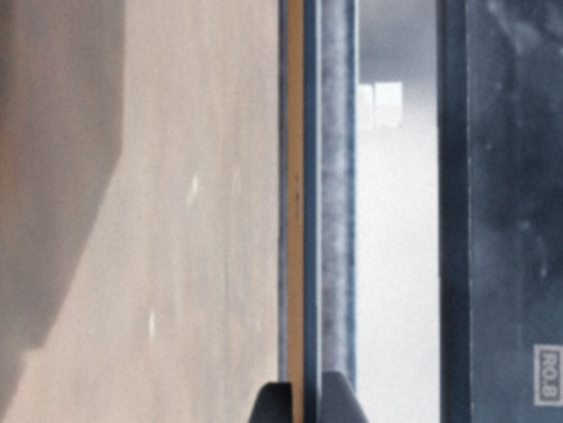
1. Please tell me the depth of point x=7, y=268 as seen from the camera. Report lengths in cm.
16cm
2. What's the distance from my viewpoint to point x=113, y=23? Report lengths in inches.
9in
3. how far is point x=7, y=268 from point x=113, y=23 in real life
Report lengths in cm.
8cm
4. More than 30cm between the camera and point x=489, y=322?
yes
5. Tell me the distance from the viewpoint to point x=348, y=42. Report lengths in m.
0.55m
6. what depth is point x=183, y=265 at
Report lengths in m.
0.29m
